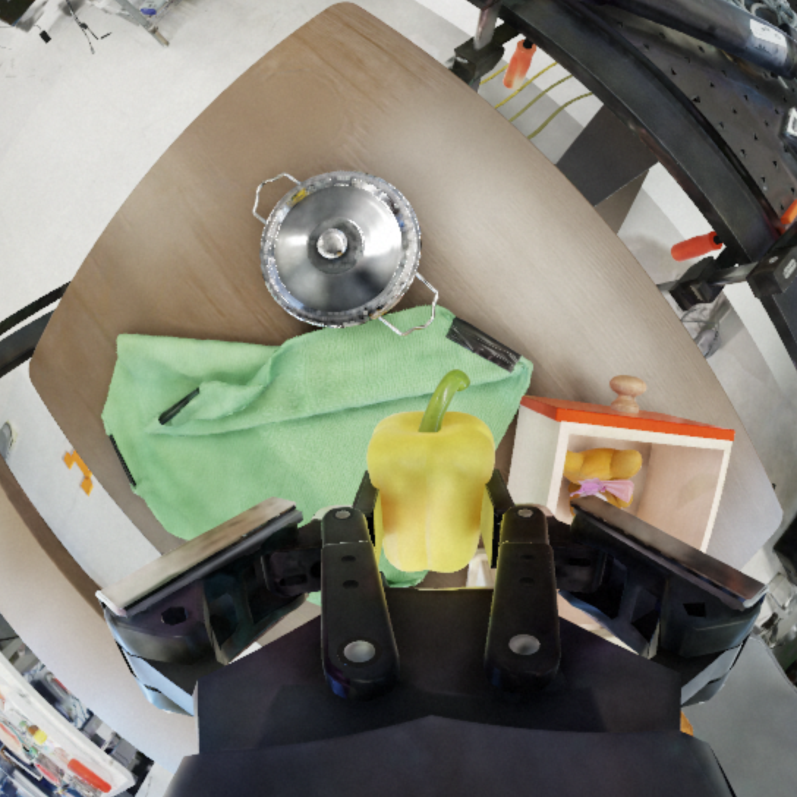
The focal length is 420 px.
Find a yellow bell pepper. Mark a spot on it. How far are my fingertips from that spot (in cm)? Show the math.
Where the fingertips would meet: pixel (431, 492), depth ≈ 15.8 cm
Yellow bell pepper: pixel (416, 460), depth ≈ 13.2 cm
Ahead = object depth - fingertip depth = 13.2 - 15.8 = -2.6 cm
Right of the fingertips ≈ -0.5 cm
Down from the fingertips ≈ -1.6 cm
Straight-line distance = √(ahead² + right² + down²) = √((-2.6)² + (-0.5)² + (-1.6)²) = 3.1 cm
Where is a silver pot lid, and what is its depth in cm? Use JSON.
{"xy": [333, 249], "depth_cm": 22.8}
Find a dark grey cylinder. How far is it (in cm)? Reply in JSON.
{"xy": [692, 0], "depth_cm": 14.5}
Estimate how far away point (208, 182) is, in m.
0.259
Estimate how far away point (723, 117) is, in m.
0.202
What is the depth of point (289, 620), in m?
0.315
